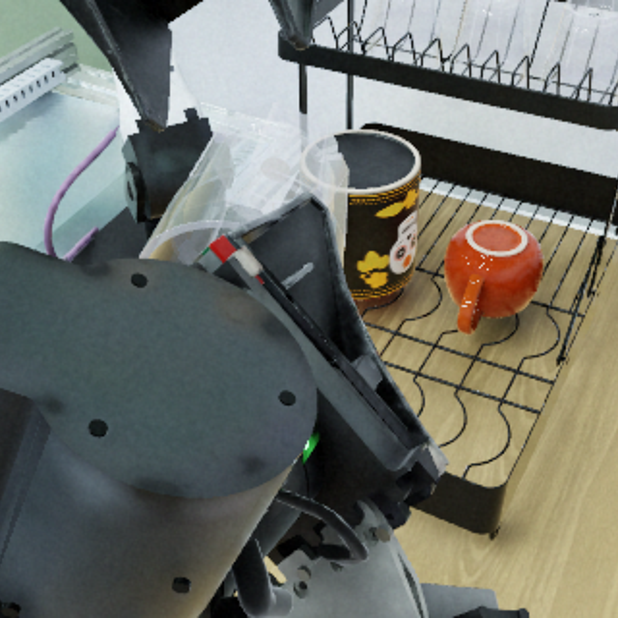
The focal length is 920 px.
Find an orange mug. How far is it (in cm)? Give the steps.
Pixel: (477, 280)
Opposite edges: (446, 285), (542, 258)
Size in the image = √((542 − 446)² + (285 − 258)²) = 100 px
Actual size ≈ 8.3 cm
Depth = focal length × actual size / size in the image = 920 × 8.3 / 100 = 76.4 cm
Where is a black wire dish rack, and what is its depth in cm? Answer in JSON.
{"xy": [535, 190], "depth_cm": 91.1}
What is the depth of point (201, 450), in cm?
15.3
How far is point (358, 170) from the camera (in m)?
0.770
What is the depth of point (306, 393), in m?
0.172
